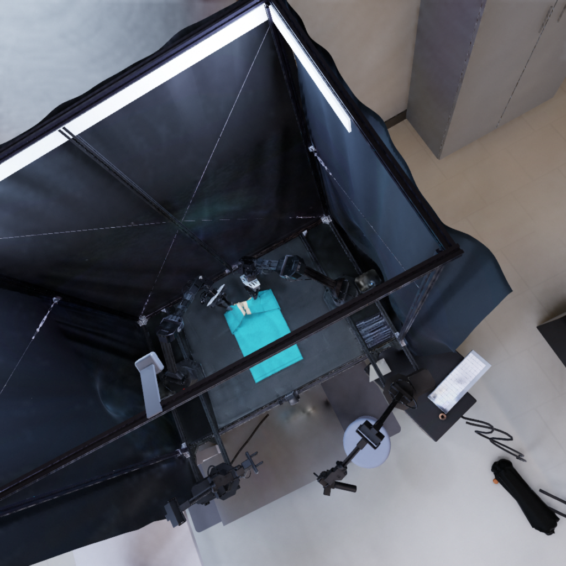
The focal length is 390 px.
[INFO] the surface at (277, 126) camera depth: 1.34 m.
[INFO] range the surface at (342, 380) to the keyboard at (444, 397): 0.77 m.
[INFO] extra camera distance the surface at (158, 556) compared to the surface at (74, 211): 0.63 m.
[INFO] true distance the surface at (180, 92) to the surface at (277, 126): 0.38 m.
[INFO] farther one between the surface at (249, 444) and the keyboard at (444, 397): The surface at (249, 444).
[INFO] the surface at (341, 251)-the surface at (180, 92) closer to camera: The surface at (180, 92).
